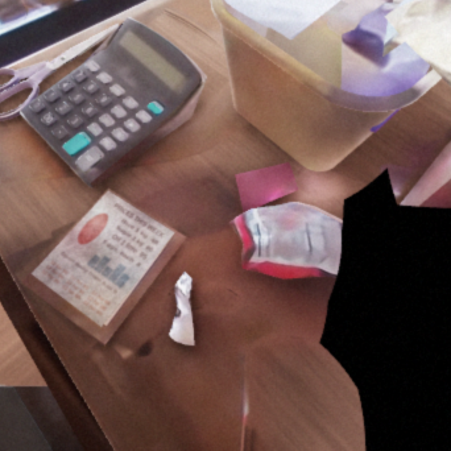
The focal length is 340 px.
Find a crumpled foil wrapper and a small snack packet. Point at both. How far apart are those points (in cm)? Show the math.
Crumpled foil wrapper: at (186, 330), depth ≈ 24.9 cm
Small snack packet: at (297, 235), depth ≈ 24.5 cm
Gap in the image plane ≈ 10.5 cm
Depth gap = 24.9 - 24.5 = 0.4 cm
Distance = sqrt(gap in the image plane^2 + depth gap^2) = sqrt(10.5^2 + 0.4^2) = 10.5 cm
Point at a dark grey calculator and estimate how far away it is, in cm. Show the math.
Location: (147, 104)
Edge pixels: (58, 154), (179, 50)
Apparent size = sqrt((179 - 58)^2 + (154 - 50)^2) = 160 px
Actual size ≈ 15.2 cm
Distance from the camera = focal length * actual size / apparent size = 340 * 15.2 / 160 = 32.3 cm
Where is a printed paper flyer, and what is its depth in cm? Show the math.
Location: (98, 252)
Edge pixels: (63, 313), (142, 209)
Apparent size = sqrt((142 - 63)^2 + (313 - 209)^2) = 131 px
Actual size ≈ 10.3 cm
Distance from the camera = focal length * actual size / apparent size = 340 * 10.3 / 131 = 26.7 cm
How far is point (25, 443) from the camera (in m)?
0.632
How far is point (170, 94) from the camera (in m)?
0.327
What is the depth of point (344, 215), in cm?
1.7
